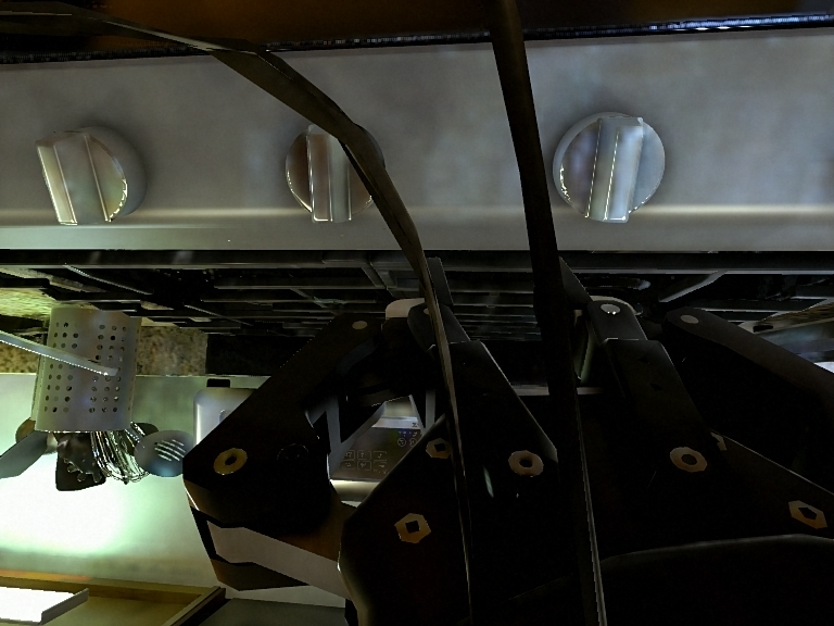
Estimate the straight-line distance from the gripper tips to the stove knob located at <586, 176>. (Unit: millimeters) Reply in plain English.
Straight-line range from the fingertips to the stove knob located at <586, 176>: 81 mm.

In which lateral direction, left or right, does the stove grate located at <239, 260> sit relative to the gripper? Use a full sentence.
The lateral correction needed for the stove grate located at <239, 260> is to the left.

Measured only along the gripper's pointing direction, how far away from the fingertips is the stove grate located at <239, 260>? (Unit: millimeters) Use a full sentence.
Along the tool axis, the stove grate located at <239, 260> sits beyond the tool tip by 146 mm.

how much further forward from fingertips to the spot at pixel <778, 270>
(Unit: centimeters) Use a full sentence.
The approach-axis offset between the TCP and the spot at pixel <778, 270> is 9.7 cm.

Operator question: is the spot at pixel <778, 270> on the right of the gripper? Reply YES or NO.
YES

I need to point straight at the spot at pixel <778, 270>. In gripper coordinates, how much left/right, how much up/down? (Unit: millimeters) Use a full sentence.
The in-plane displacement from the gripper axis to the spot at pixel <778, 270> amounts to 191 mm right and 41 mm down.

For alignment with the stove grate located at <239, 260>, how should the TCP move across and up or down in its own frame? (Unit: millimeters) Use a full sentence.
The sideways and vertical offset from the gripper's axis to the stove grate located at <239, 260> is 136 mm left and 50 mm down.

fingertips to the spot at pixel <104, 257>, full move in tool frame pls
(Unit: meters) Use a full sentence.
Using the gripper's own axes, the move from the fingertips to the spot at pixel <104, 257> is 0.232 m left, 0.052 m down and 0.162 m forward.

